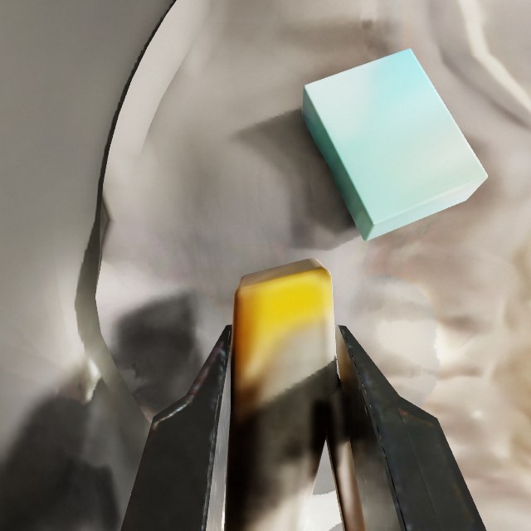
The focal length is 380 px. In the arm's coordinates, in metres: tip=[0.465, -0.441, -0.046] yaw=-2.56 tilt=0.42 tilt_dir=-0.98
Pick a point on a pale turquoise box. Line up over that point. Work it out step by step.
Pale turquoise box: pixel (429, 160)
Going straight down, the gripper lands at: (284, 325)
Error right in the picture ≈ 0.038 m
Error up in the picture ≈ 0.045 m
Picture right, in the arm's axes = (cos(yaw), sin(yaw)) = (cos(-2.56), sin(-2.56)) = (-0.836, -0.549)
Picture up, in the arm's axes = (-sin(yaw), cos(yaw)) = (0.549, -0.836)
Move = error right * picture right + error up * picture up = 0.038 * (-0.836, -0.549) + 0.045 * (0.549, -0.836) = (-0.007, -0.058) m
Goal = tip + move = (0.465, -0.441) + (-0.007, -0.058) = (0.458, -0.499) m
Distance to move = sqrt((-0.007)^2 + (-0.058)^2) = 0.058 m
Lined up before the move (within 0.02 m)? 0.058 >= 0.02, so no
